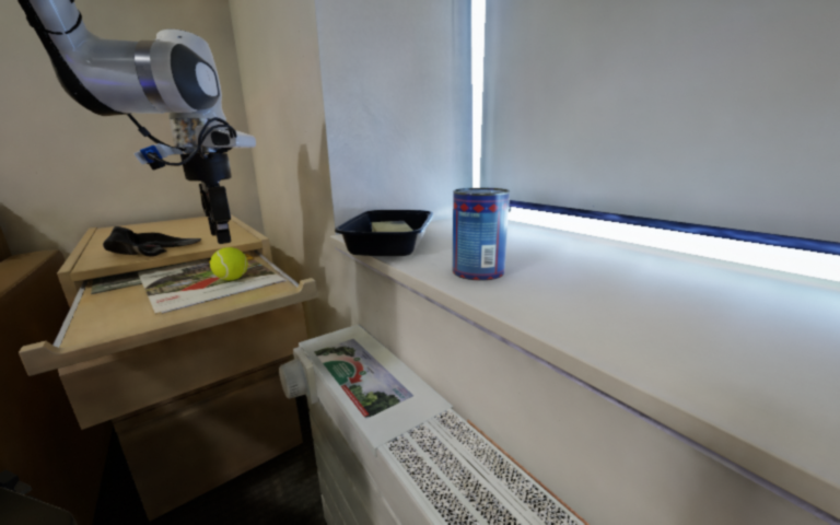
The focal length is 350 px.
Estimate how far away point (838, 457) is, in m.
0.191
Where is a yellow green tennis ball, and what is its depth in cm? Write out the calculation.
Position in the image: (229, 266)
Endpoints: (229, 247), (229, 279)
Size in pixels = 279 - 247 = 32 px
Real size ≈ 6.5 cm
Depth = focal length · real size / size in pixels = 350 · 6.5 / 32 = 71.1 cm
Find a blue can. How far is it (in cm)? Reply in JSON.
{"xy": [470, 206], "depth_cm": 43.2}
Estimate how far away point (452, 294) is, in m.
0.416
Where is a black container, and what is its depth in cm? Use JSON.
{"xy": [408, 241], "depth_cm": 55.5}
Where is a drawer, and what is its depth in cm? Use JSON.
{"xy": [249, 415], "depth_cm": 95.4}
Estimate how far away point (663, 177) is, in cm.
56.3
